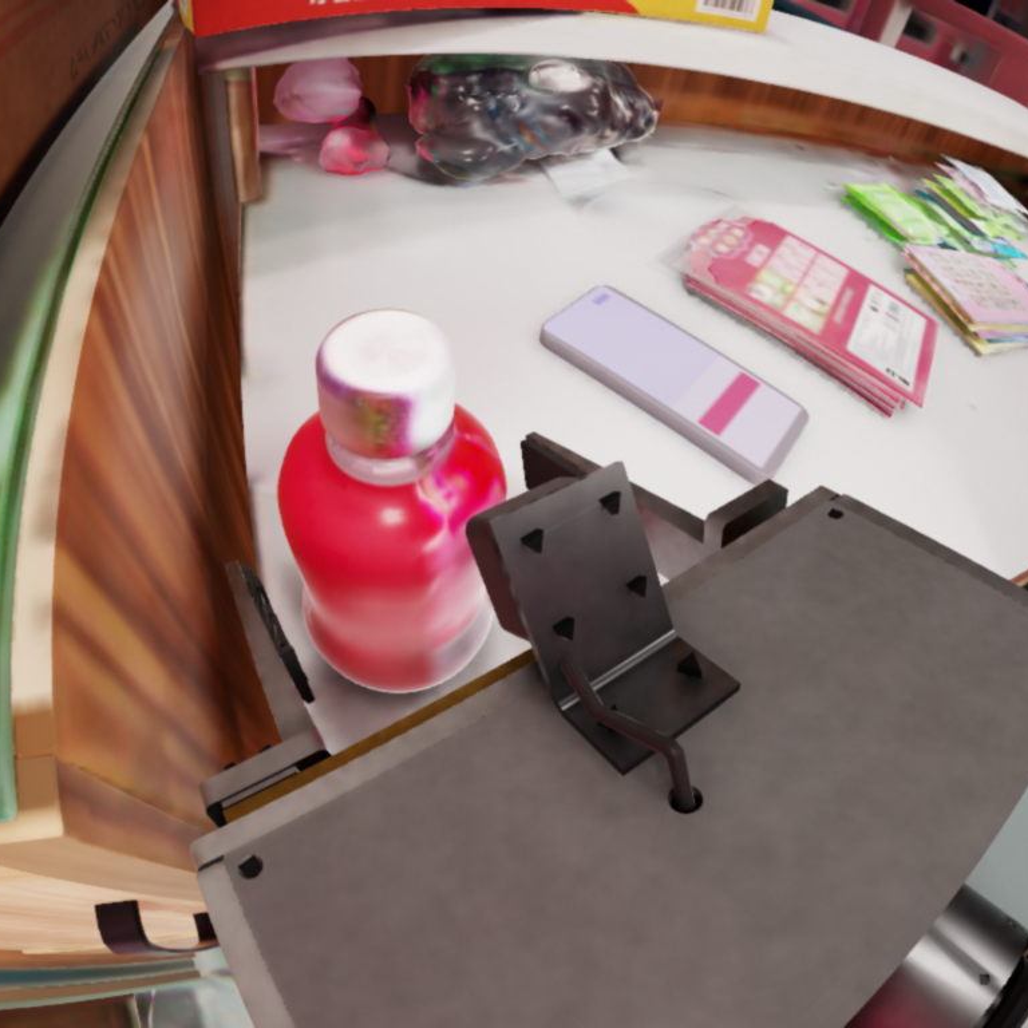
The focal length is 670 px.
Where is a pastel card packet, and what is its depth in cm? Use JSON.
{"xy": [983, 284], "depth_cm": 52.5}
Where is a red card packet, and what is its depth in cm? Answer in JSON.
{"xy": [735, 260], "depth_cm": 44.4}
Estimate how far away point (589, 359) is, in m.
0.360
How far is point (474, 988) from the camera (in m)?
0.072
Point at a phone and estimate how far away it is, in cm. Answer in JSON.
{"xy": [667, 391], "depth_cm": 35.7}
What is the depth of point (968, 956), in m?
0.067
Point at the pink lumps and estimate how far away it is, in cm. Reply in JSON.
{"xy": [336, 87], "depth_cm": 41.3}
